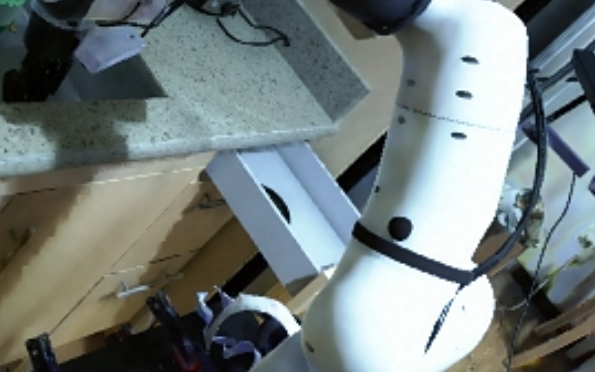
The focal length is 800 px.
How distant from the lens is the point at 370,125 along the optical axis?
5.146 ft

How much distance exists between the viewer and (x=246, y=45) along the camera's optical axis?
5.097 feet

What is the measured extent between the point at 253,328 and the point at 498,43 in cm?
68.8

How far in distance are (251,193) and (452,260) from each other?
0.74 meters

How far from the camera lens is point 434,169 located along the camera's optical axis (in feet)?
2.24

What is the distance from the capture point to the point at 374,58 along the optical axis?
1546 mm

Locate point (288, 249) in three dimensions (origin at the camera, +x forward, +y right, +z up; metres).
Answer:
(1.366, -0.015, -0.104)

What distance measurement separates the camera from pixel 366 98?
5.139 ft

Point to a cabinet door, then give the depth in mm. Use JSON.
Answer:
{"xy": [51, 238], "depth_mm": 1257}

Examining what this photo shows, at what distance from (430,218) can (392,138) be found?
80 millimetres

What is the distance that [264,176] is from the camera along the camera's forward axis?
1548 millimetres

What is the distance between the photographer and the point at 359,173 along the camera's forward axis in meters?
1.67

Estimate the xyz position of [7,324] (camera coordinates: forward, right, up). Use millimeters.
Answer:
(1470, -527, -248)

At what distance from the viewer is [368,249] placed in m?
0.70
